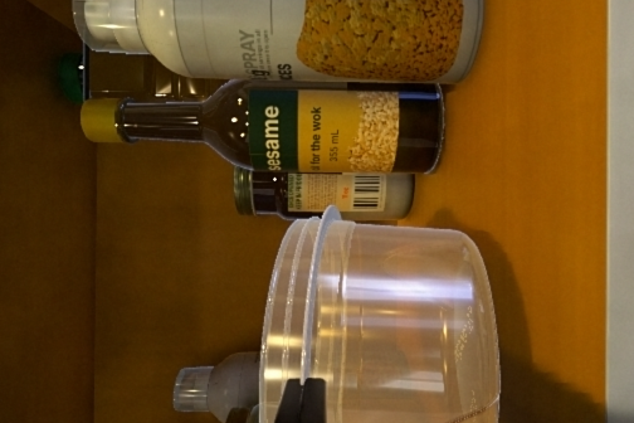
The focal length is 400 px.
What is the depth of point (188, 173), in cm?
37.8
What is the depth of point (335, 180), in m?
0.302
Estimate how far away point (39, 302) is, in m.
0.298
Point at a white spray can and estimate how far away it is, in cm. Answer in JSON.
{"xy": [185, 33], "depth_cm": 18.3}
